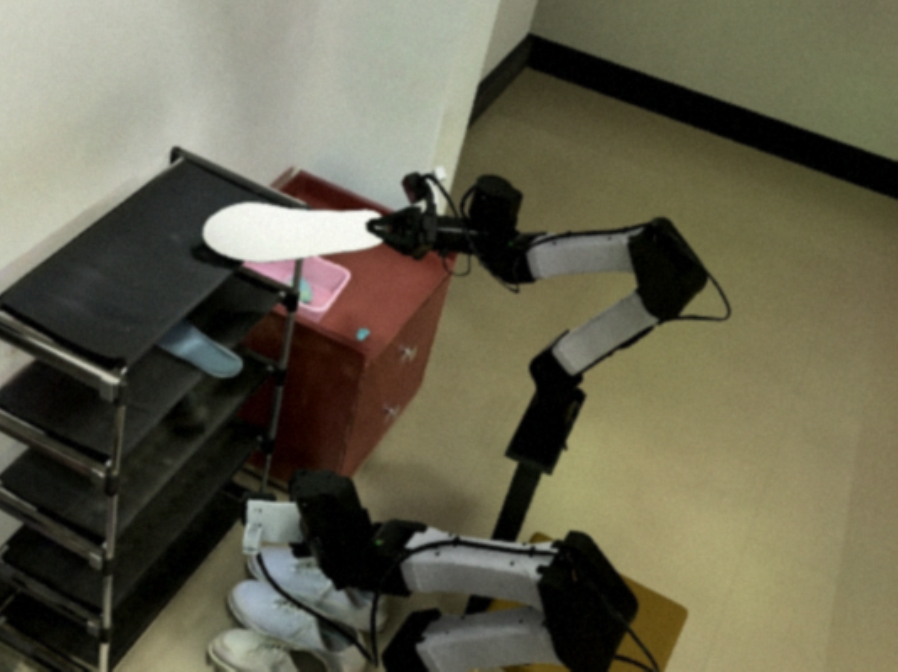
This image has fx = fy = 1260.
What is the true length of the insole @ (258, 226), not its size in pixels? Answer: 0.8ft
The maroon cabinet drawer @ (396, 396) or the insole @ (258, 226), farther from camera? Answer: The maroon cabinet drawer
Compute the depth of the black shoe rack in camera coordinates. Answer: 6.1ft
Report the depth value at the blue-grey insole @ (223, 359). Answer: 6.7ft
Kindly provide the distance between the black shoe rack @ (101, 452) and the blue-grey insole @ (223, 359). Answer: 0.9ft
